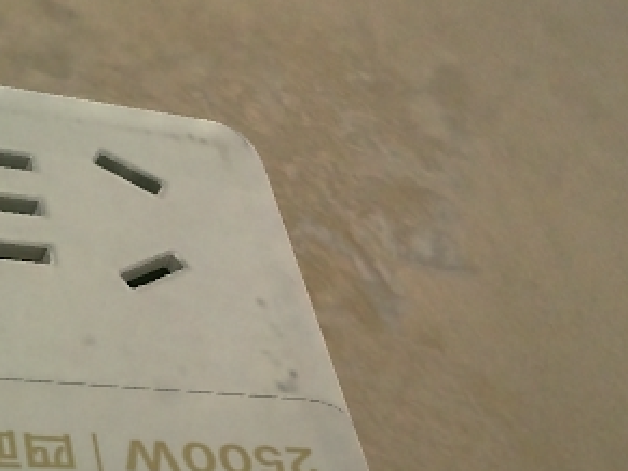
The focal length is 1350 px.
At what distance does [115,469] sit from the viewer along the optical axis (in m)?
0.112

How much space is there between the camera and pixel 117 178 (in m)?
0.139

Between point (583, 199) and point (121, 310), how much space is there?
0.610 feet

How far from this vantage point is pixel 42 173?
134mm

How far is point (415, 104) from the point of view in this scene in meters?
0.293

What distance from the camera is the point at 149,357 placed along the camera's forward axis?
123mm

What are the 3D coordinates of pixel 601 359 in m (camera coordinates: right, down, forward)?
(0.054, 0.023, 0.256)

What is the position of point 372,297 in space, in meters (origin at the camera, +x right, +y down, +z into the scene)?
(0.010, 0.011, 0.240)

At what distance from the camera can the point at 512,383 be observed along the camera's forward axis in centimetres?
24.0

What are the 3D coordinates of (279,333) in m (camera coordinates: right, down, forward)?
(-0.003, 0.010, 0.133)

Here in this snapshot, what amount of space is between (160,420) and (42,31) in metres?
0.150

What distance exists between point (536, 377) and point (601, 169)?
79 mm

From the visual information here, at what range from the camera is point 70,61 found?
0.250 meters

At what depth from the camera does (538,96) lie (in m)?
0.319

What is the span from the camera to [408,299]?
0.244 m

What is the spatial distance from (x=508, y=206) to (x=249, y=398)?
0.163 m

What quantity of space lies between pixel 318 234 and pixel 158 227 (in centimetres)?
11.1

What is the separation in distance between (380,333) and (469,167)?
0.206 ft
